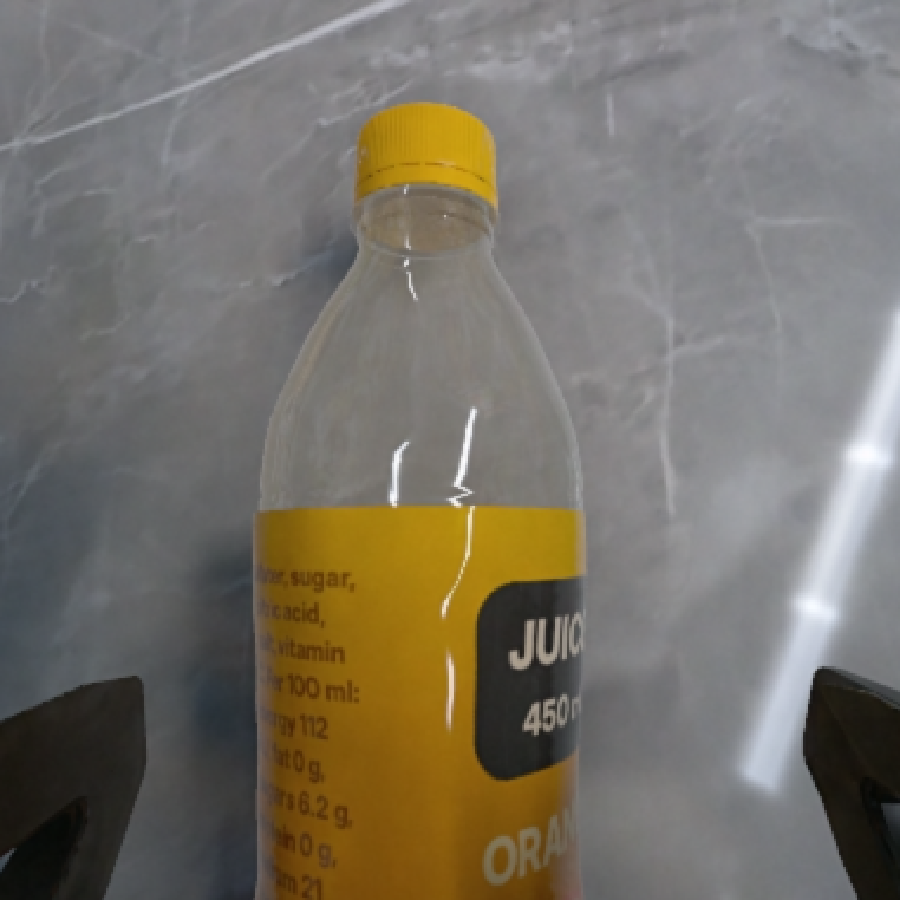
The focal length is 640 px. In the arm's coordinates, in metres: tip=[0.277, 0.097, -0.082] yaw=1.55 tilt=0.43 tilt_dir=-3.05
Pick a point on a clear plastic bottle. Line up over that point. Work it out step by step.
Clear plastic bottle: pixel (419, 364)
Spot straight below the gripper: (473, 711)
Error right in the image ≈ -0.008 m
Error up in the image ≈ 0.051 m
Image right, in the arm's axes = (cos(yaw), sin(yaw)) = (cos(1.55), sin(1.55)) = (0.021, 1.000)
Image up, in the arm's axes = (-sin(yaw), cos(yaw)) = (-1.000, 0.021)
Move = error right × image right + error up × image up = -0.008 × (0.021, 1.000) + 0.051 × (-1.000, 0.021) = (-0.051, -0.007) m
New position = tip + move = (0.277, 0.097) + (-0.051, -0.007) = (0.226, 0.090) m
Distance to move = √((-0.051)² + (-0.007)²) = 0.051 m
Lined up to begin with (within 0.02 m)? 0.051 ≥ 0.02, so no
